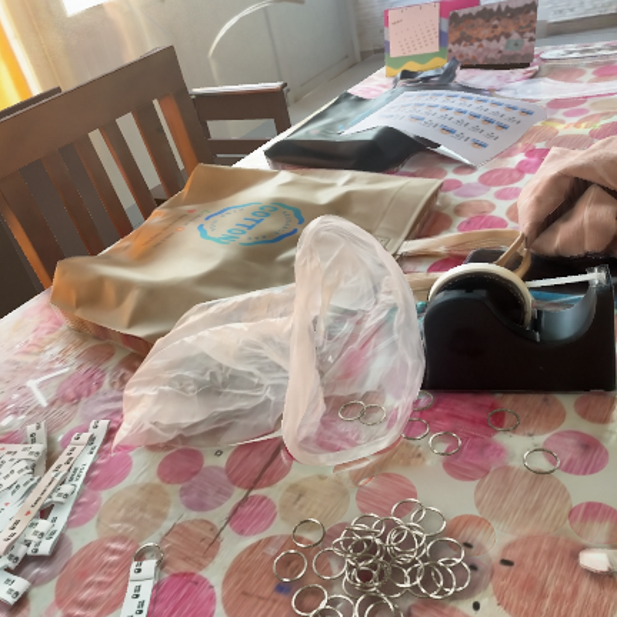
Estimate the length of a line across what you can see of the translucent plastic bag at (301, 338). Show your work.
True size ≈ 22.8 cm
Edges: (168, 333), (422, 344)
Size in pixels = √((422 − 168)² + (344 − 333)²) = 254 px
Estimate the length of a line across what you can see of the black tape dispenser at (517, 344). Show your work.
True size ≈ 9.6 cm
Edges: (517, 389), (518, 277)
Size in pixels = √((518 − 517)² + (389 − 277)²) = 112 px
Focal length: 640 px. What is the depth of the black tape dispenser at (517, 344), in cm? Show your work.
Depth = focal length × true size / size in pixels = 640 × 9.6 / 112 = 54.9 cm
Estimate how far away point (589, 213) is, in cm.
61.2
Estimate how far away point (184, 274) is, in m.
0.744
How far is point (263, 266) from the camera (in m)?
0.748
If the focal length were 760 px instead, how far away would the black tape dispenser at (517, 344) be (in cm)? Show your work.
Depth = focal length × true size / size in pixels = 760 × 9.6 / 112 = 65.1 cm
